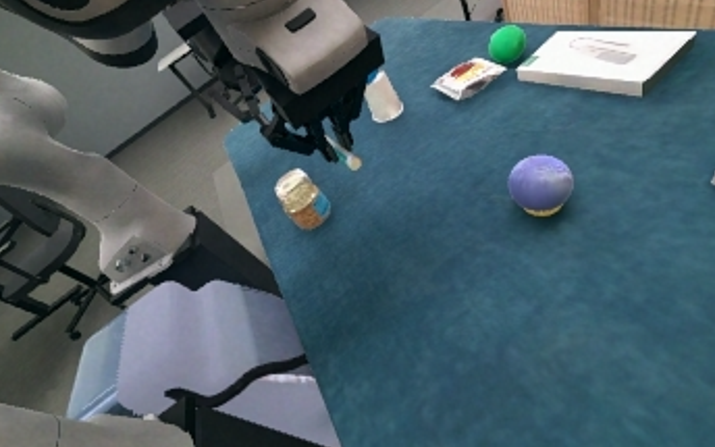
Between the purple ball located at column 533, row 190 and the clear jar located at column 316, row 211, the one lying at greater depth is the clear jar.
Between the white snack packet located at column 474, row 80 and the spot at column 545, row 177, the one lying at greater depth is the white snack packet located at column 474, row 80.
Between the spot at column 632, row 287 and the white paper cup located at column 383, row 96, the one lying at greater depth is the white paper cup located at column 383, row 96.
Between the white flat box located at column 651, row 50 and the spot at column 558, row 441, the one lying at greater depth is the white flat box located at column 651, row 50.
